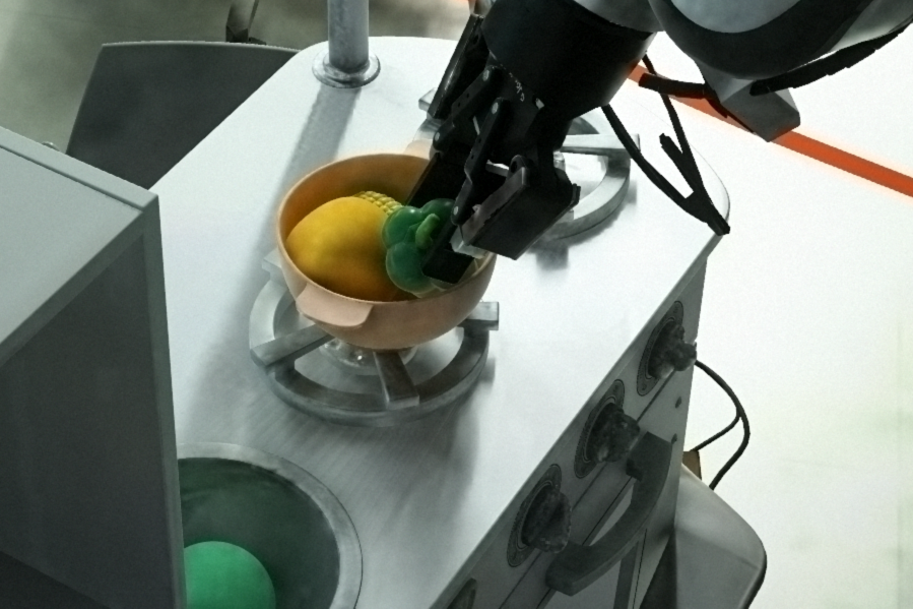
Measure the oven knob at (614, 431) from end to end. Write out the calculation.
Real size ≈ 3.2 cm
Endpoints: (600, 462), (624, 413)
Size in pixels = √((624 - 600)² + (462 - 413)²) = 55 px
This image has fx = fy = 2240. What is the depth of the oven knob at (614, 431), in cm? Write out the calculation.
Distance = focal length × real size / size in pixels = 2240 × 3.2 / 55 = 130.3 cm
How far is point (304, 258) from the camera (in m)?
1.16
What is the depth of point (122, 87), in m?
1.60
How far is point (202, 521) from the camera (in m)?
1.17
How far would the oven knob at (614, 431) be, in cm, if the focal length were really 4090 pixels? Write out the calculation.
Distance = focal length × real size / size in pixels = 4090 × 3.2 / 55 = 238.0 cm
